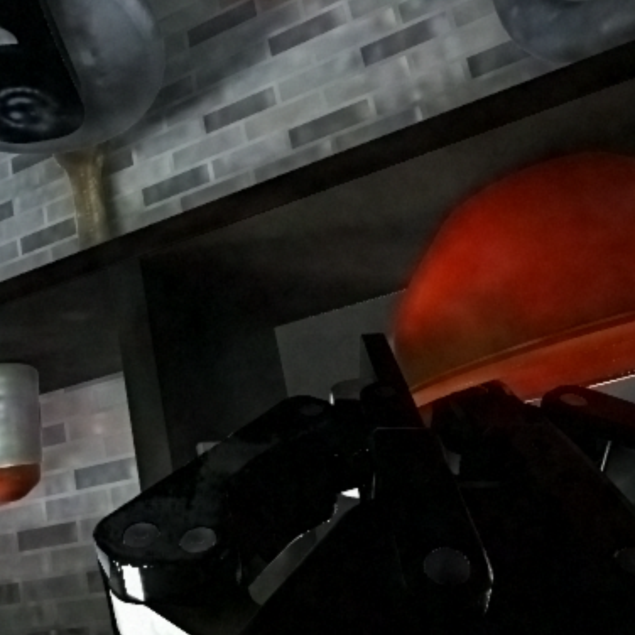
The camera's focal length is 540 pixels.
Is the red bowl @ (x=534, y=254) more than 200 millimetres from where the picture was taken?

No.

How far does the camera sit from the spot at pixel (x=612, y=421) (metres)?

Its depth is about 0.112 metres.

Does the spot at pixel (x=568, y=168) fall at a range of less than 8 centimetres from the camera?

No.

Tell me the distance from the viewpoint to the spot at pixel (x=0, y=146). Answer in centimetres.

The camera is 27.5 centimetres from the spot at pixel (x=0, y=146).

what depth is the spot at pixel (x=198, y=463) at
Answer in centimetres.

Somewhere near 9.6 centimetres.

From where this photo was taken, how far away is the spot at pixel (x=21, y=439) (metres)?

The depth is 0.222 metres.

